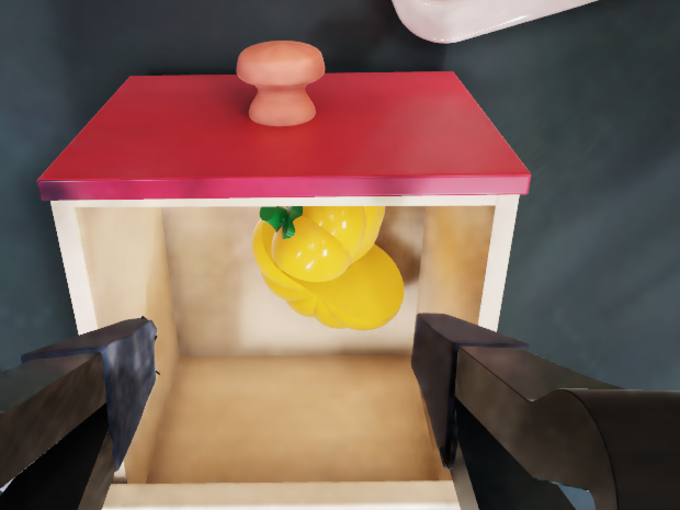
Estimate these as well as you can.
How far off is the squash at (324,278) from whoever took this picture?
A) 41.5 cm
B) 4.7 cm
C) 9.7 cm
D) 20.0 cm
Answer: D) 20.0 cm
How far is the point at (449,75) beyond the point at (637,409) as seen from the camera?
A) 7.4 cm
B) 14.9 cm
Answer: B) 14.9 cm
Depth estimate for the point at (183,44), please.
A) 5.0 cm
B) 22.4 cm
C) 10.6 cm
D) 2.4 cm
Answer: B) 22.4 cm
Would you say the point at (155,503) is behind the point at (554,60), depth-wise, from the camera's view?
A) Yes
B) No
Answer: B) No
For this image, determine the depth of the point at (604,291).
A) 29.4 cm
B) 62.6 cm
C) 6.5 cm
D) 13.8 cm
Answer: A) 29.4 cm
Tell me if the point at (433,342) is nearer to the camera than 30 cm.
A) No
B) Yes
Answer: B) Yes
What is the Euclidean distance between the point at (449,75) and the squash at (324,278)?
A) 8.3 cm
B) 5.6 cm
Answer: A) 8.3 cm
